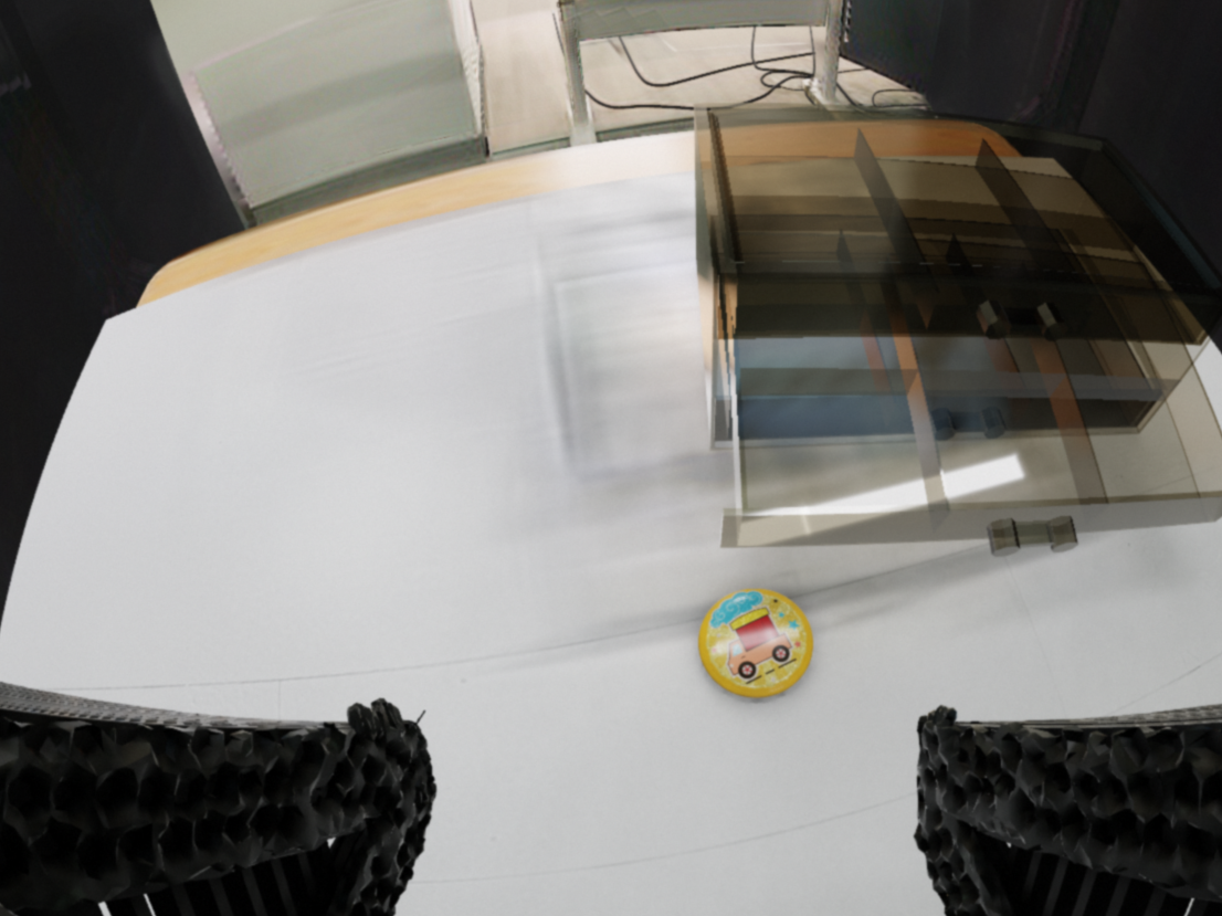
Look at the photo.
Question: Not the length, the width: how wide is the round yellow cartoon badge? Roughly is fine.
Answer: approximately 0.04 m

